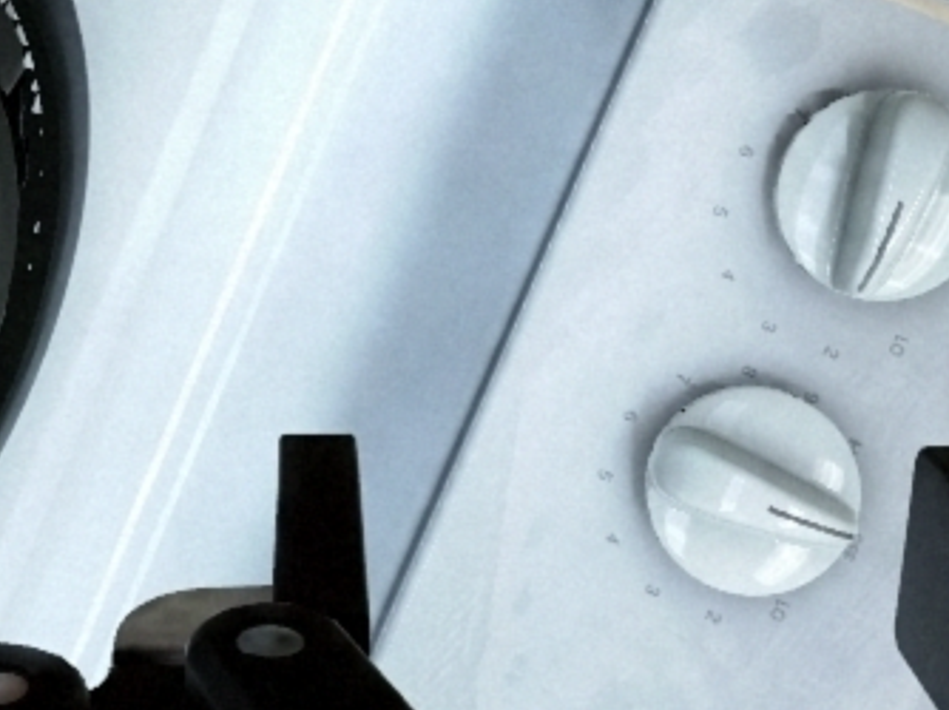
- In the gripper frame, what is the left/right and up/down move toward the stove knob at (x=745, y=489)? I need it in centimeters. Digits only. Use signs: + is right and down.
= [7.3, 9.6]
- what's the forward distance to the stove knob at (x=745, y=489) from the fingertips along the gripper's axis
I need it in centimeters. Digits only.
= 21.1
